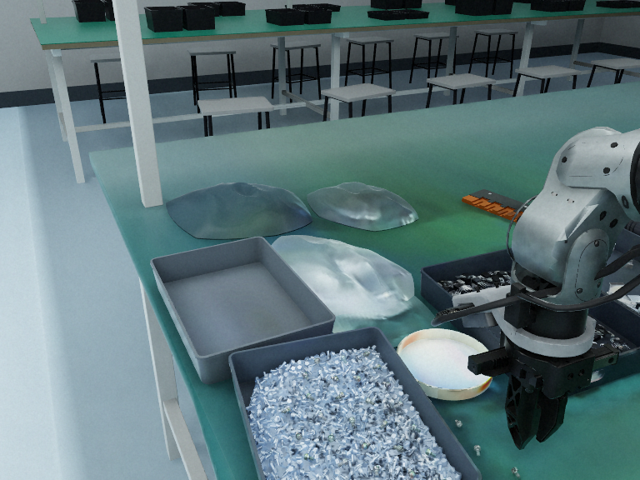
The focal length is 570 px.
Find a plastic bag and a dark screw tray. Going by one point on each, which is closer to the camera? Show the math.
Plastic bag: at (259, 209), depth ≈ 88.0 cm
Dark screw tray: at (247, 362), depth ≈ 55.0 cm
Depths: 55.0 < 88.0
Closer to the camera: dark screw tray
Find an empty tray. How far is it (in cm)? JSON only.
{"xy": [230, 316], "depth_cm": 66.1}
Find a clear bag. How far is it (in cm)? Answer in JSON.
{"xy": [367, 205], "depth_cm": 89.7}
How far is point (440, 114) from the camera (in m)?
1.493
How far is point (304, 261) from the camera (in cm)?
74.0
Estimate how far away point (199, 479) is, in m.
1.117
